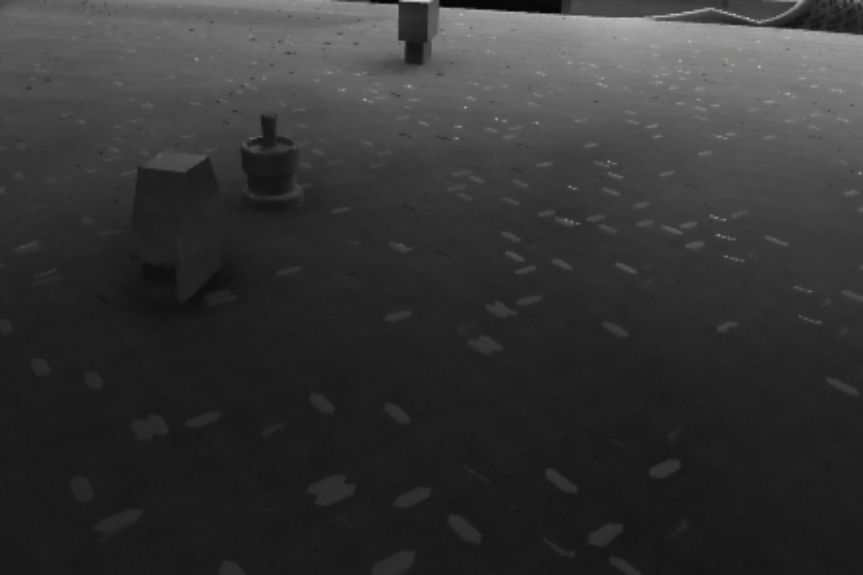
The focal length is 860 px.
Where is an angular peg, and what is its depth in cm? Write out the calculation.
Pixel: (173, 270)
Edge pixels: (170, 305), (187, 153)
Size in the image = √((187 − 170)² + (305 − 153)²) = 153 px
Physical size ≈ 2.9 cm
Distance = focal length × physical size ÷ size in the image = 860 × 2.9 ÷ 153 = 16.3 cm
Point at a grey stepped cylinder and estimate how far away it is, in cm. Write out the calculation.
Pixel: (262, 165)
Edge pixels: (269, 112), (273, 210)
Size in the image = √((273 − 269)² + (210 − 112)²) = 98 px
Physical size ≈ 2.3 cm
Distance = focal length × physical size ÷ size in the image = 860 × 2.3 ÷ 98 = 20.2 cm
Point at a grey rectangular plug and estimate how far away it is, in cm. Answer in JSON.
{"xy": [418, 28], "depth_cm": 34.6}
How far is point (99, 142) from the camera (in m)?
0.252
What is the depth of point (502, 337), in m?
0.153
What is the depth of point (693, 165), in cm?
24.6
